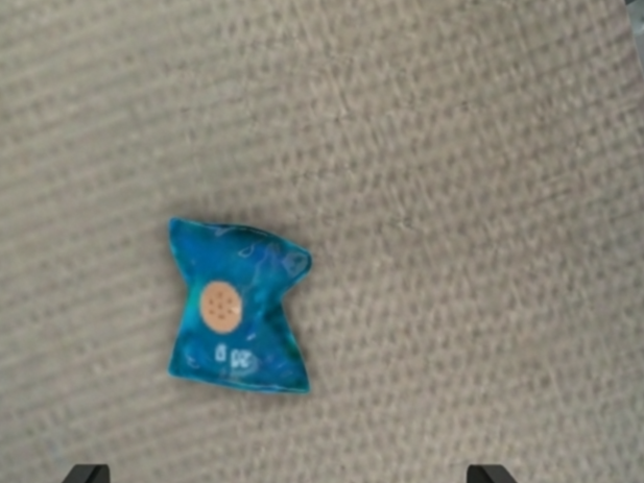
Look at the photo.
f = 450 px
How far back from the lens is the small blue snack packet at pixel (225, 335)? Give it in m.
Approximately 0.210 meters.
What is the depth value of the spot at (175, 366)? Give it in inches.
It's 8.5 inches away.
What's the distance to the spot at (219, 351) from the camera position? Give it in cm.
21.3 centimeters from the camera.
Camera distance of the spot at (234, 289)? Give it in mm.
207 millimeters from the camera.
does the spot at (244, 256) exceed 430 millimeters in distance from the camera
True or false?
False
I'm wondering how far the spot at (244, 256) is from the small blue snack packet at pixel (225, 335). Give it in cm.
My estimate is 3.8 centimeters.
